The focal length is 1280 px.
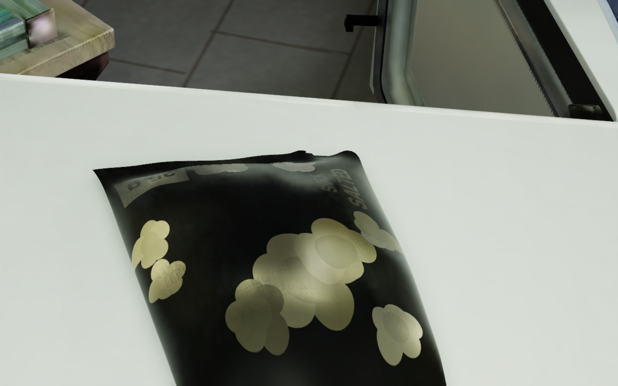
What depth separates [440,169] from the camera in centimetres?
55.3

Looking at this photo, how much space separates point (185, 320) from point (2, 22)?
108.1cm

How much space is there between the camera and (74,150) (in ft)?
1.809

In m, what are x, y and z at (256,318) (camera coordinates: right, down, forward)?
(-0.018, 0.043, 0.437)

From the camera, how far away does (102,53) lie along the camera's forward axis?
151.2 centimetres

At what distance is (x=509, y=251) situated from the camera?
20.32 inches

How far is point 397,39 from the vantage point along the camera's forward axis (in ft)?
3.254

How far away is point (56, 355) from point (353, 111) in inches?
7.38

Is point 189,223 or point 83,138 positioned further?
point 83,138

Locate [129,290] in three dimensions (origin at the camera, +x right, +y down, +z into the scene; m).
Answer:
(-0.069, 0.038, 0.491)

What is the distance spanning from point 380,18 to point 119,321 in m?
0.588

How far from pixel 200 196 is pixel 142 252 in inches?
1.30

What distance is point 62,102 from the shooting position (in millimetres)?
577

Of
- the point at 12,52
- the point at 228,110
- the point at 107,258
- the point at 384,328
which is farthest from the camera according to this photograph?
the point at 12,52

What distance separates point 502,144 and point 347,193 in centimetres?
9.2

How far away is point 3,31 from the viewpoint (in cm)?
142.9

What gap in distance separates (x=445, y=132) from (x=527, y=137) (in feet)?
0.120

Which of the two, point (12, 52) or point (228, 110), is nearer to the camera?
point (228, 110)

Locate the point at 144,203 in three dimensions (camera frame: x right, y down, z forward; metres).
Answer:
(-0.064, 0.004, 0.498)

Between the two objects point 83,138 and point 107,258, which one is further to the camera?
point 83,138

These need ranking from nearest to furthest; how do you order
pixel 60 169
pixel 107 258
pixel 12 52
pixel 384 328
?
pixel 384 328
pixel 107 258
pixel 60 169
pixel 12 52

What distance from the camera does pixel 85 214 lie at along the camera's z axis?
0.522 m

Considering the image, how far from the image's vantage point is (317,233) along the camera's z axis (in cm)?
47.6
